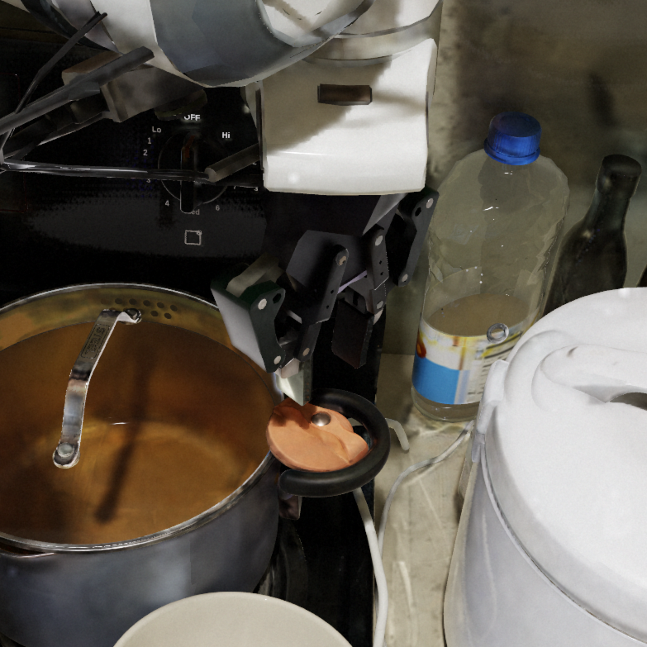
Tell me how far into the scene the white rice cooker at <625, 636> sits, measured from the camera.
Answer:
20.5 in.
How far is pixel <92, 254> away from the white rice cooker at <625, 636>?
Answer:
18.7 in.
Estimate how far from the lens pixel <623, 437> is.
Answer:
22.2 in.
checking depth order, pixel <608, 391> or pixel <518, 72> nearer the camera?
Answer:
Pixel <608, 391>.
